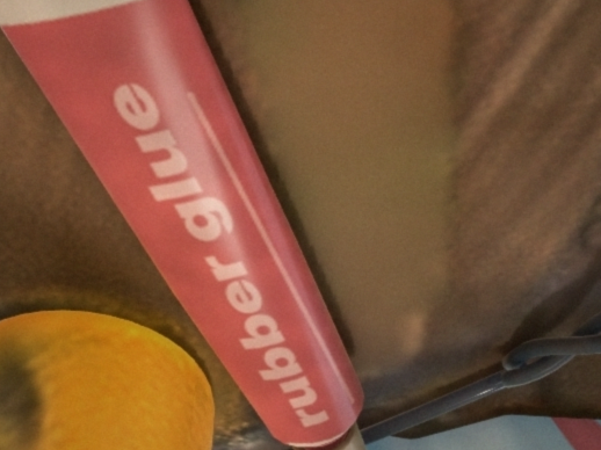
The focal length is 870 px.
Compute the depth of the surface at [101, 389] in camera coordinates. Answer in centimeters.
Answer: 14.2 centimeters
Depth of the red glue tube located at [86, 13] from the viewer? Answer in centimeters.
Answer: 10.6 centimeters
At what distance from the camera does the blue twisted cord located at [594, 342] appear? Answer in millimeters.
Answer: 143 millimeters
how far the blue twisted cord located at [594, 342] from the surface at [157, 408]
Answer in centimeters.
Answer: 7.3 centimeters
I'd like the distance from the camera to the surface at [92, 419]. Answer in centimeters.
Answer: 13.7 centimeters
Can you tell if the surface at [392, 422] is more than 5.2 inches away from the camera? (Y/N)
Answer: Y
